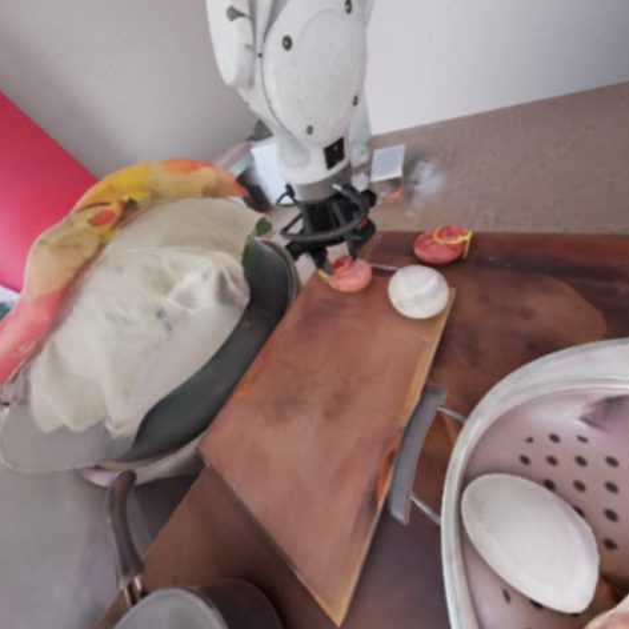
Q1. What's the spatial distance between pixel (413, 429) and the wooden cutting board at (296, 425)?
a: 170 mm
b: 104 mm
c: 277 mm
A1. a

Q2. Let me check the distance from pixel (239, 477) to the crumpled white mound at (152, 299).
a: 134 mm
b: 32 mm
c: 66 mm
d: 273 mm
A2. d

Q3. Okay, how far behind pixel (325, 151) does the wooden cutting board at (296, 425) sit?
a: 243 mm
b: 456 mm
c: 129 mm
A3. c

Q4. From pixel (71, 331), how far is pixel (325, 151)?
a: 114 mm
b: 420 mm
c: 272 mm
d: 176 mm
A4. b

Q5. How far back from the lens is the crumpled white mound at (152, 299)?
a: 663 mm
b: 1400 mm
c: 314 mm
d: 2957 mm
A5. c

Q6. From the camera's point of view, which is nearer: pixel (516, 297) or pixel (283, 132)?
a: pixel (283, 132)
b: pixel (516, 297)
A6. a

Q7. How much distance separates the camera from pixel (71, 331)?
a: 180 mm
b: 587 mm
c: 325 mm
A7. c

